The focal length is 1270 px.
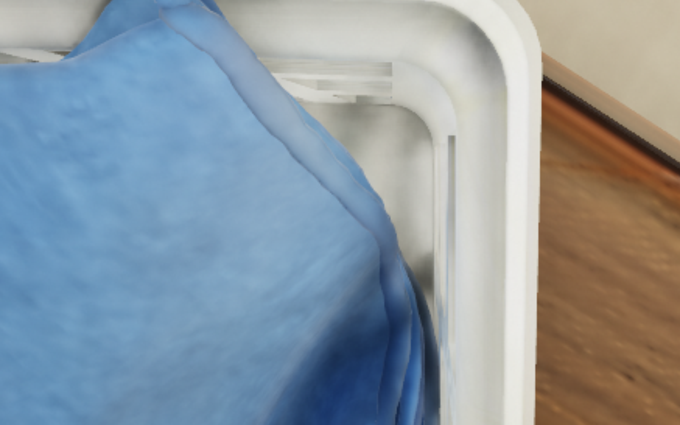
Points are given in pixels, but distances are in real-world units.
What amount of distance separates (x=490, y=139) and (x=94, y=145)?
0.109ft

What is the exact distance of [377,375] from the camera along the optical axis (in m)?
0.160

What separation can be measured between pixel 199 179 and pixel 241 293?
18 mm

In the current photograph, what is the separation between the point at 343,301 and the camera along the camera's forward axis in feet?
0.494

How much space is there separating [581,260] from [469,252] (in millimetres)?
59

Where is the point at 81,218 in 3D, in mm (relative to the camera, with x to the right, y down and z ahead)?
(-22, 1, 111)

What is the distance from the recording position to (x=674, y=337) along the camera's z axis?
16.7cm

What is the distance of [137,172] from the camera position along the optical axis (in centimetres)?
10.9

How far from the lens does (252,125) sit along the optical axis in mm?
108

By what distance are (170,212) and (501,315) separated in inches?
1.20

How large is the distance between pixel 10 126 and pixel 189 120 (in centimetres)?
1.5

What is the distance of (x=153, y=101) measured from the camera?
106 mm

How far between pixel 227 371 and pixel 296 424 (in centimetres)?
3.4

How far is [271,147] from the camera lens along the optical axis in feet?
0.362

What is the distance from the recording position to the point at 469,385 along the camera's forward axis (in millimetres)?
116

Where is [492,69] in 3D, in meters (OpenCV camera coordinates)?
(0.013, -0.012, 0.108)

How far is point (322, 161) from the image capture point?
0.375 ft

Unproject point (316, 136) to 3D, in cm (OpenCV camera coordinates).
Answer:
(-0.2, -0.7, 11.2)
